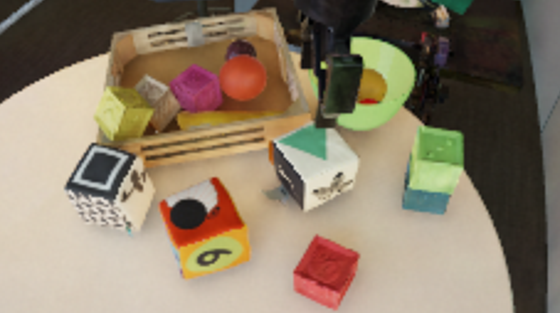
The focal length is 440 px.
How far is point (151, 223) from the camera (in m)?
0.53
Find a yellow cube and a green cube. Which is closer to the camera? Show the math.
Yellow cube: pixel (134, 117), depth: about 56.6 cm
Green cube: pixel (447, 146), depth: about 49.2 cm
Depths: 49.2 < 56.6
Closer: green cube
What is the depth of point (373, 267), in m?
0.49
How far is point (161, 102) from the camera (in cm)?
61.7
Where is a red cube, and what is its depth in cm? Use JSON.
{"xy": [334, 262], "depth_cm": 44.6}
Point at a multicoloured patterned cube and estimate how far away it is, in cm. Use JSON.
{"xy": [215, 225], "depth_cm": 43.8}
